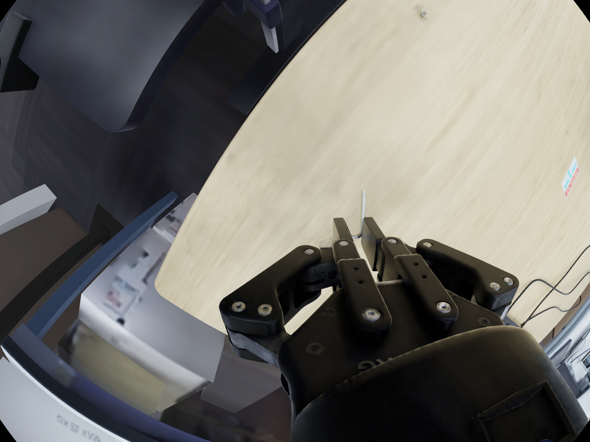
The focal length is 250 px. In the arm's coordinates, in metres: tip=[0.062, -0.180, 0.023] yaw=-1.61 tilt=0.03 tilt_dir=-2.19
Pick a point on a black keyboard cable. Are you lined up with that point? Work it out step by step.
Black keyboard cable: pixel (541, 280)
Where the gripper would land: (343, 210)
Error right in the picture ≈ 0.348 m
Error up in the picture ≈ -0.126 m
Picture right, in the arm's axes = (cos(yaw), sin(yaw)) = (cos(-1.61), sin(-1.61)) = (-0.039, -0.999)
Picture up, in the arm's axes = (-sin(yaw), cos(yaw)) = (0.999, -0.039)
Move = error right · picture right + error up · picture up = 0.348 · (-0.039, -0.999) + (-0.126) · (0.999, -0.039) = (-0.139, -0.343) m
New position = tip + move = (0.062, -0.180) + (-0.139, -0.343) = (-0.077, -0.523) m
Distance to move = √((-0.139)² + (-0.343)²) = 0.370 m
Lined up (within 0.02 m)? 0.370 ≥ 0.02, so no
